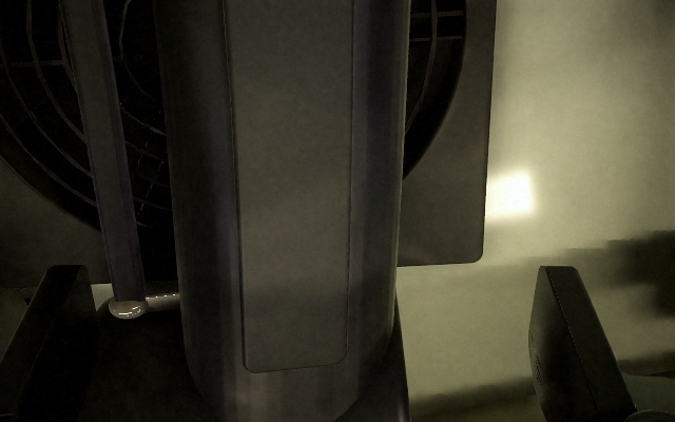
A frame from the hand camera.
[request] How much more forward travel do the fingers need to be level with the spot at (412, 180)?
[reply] Around 2.8 cm.
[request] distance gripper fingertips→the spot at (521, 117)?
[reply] Around 6.6 cm.
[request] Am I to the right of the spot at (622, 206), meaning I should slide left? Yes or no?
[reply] No.
